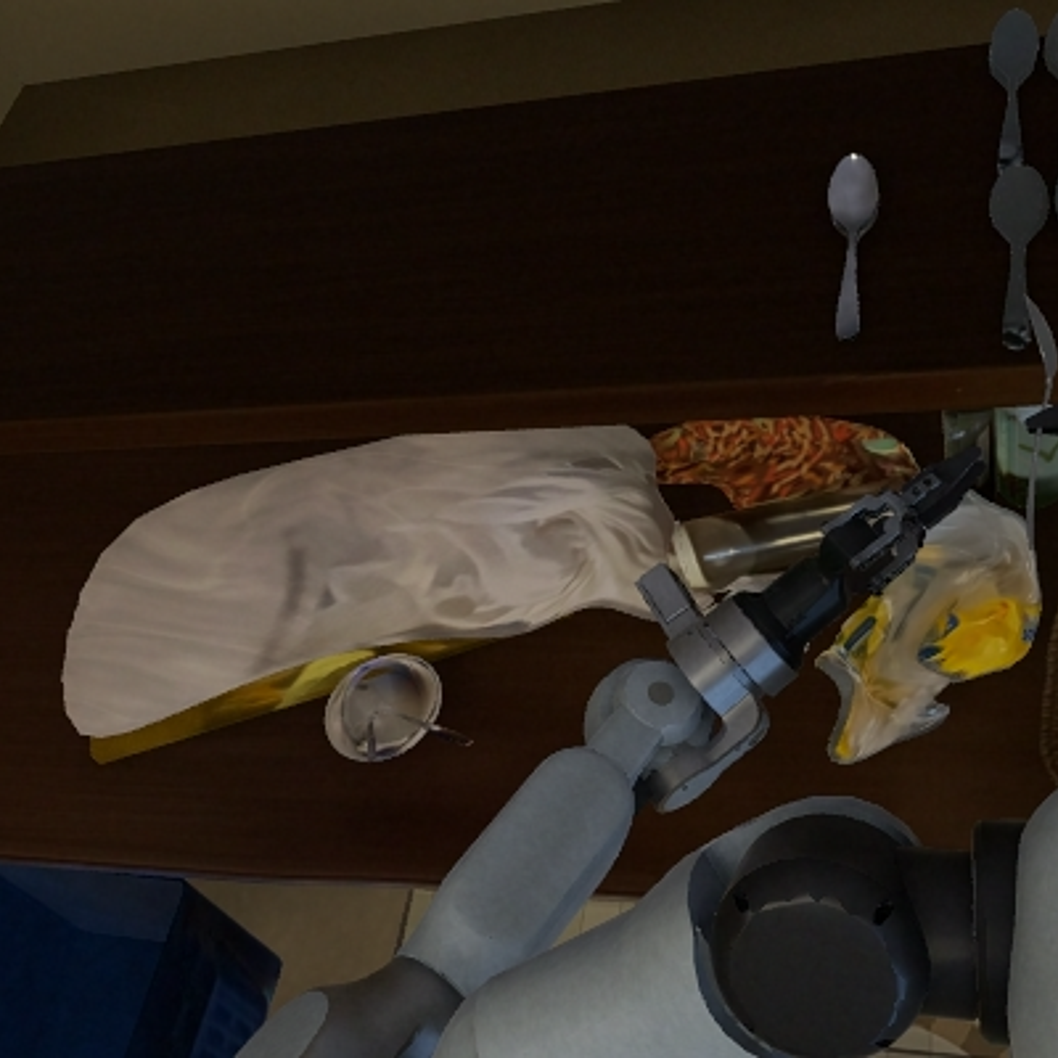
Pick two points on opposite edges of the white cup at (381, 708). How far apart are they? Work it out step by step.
True span ≈ 12.9 cm
Endpoints: (338, 752), (427, 663)
Apparent span = √((427 − 338)² + (752 − 663)²) = 126 px
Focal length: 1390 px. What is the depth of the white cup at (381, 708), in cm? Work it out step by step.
Depth = focal length × true span ÷ apparent span = 1390 × 12.9 ÷ 126 = 142.3 cm
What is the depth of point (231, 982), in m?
1.584
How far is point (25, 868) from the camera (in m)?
1.597
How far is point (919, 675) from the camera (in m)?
1.260
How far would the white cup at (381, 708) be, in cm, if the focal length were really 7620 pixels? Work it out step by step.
Depth = focal length × true span ÷ apparent span = 7620 × 12.9 ÷ 126 = 780.1 cm
